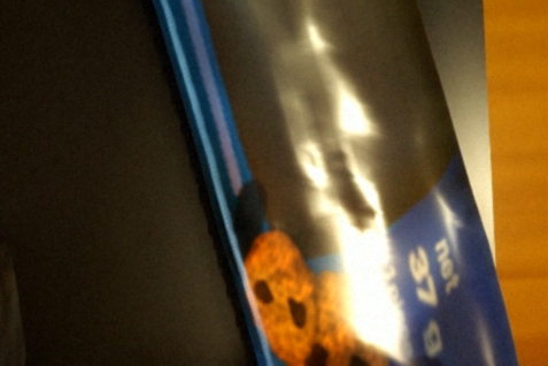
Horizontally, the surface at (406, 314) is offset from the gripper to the right.
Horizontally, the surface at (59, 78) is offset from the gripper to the left.
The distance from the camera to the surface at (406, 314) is 16.6 centimetres.
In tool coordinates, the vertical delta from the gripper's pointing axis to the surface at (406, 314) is 2.7 centimetres down.
